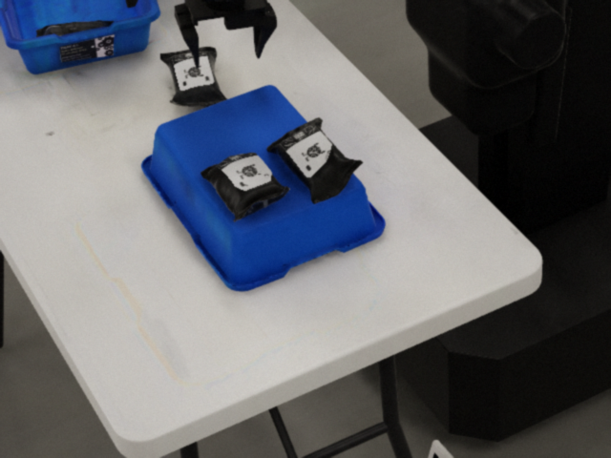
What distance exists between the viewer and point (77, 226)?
7.083ft

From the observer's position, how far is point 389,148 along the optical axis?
224.2cm

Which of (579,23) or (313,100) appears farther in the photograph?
(579,23)

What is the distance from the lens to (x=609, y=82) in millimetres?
2705

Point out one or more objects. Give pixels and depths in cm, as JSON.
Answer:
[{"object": "black packet", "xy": [312, 152], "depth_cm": 205.8}]

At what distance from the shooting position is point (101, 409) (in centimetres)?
190.5

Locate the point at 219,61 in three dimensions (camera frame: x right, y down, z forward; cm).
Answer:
(-13.4, -25.9, 242.9)

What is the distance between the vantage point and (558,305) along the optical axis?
2.692 m

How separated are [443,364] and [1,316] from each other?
2.884 feet

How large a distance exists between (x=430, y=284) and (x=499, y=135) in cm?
81.6

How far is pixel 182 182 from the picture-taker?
6.960 ft

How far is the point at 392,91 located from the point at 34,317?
3.319 feet

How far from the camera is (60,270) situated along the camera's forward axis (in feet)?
6.870

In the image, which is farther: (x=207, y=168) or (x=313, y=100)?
(x=313, y=100)

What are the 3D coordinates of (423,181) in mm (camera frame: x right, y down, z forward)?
(164, -66, 2182)

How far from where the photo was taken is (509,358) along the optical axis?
103.09 inches

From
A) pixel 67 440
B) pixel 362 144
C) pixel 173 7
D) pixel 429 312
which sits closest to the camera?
pixel 429 312

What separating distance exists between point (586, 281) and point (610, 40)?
41.8 cm
